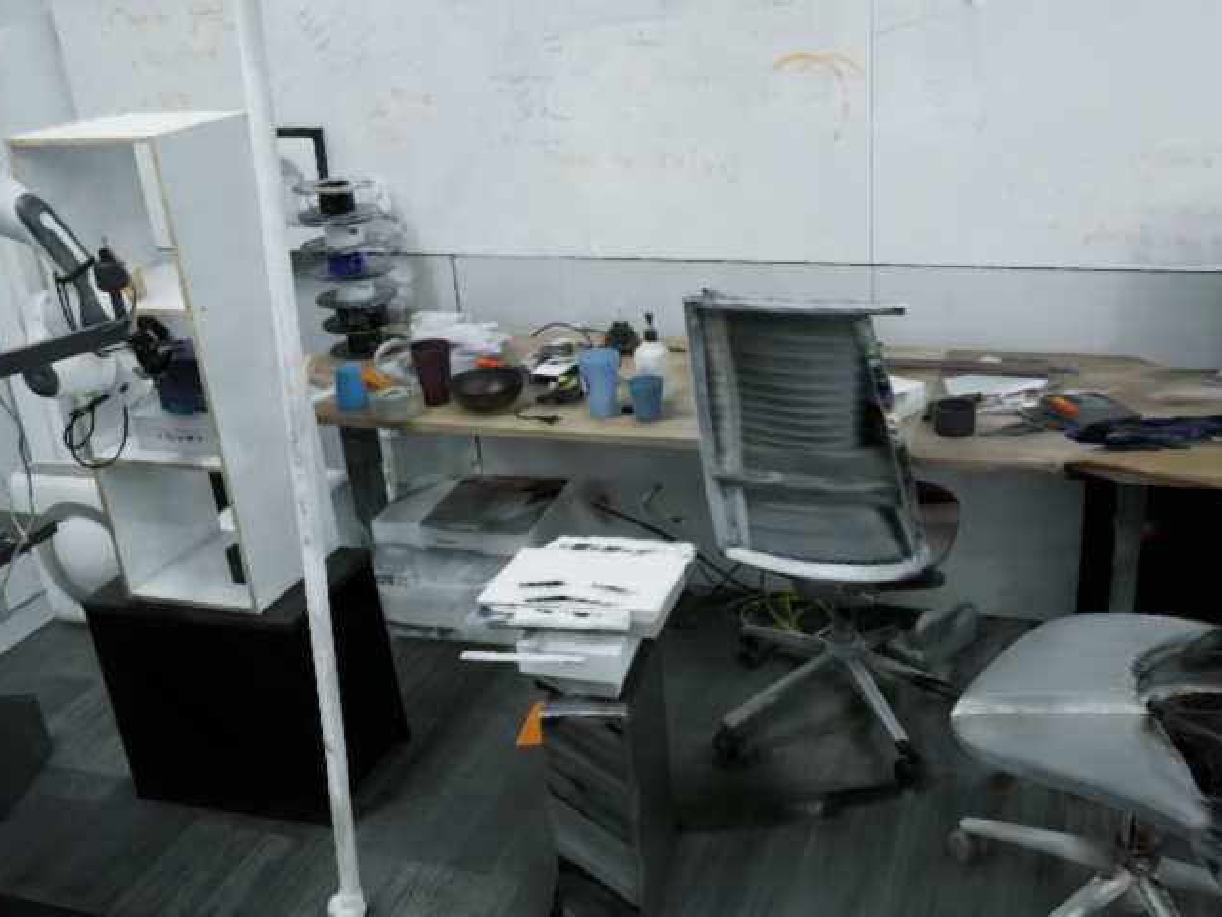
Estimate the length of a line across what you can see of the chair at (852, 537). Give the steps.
Physical span ≈ 48.7 cm
Edges: (716, 548), (956, 530)
Span in pixels = √((956 − 716)² + (548 − 530)²) = 241 px
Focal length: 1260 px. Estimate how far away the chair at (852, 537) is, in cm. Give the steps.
Distance from the camera = focal length × physical span / span in pixels = 1260 × 48.7 / 241 = 254.6 cm
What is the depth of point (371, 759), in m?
2.70
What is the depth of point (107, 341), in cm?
169.4
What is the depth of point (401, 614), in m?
3.23
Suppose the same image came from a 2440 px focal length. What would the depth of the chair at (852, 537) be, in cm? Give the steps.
Distance from the camera = focal length × physical span / span in pixels = 2440 × 48.7 / 241 = 493.1 cm
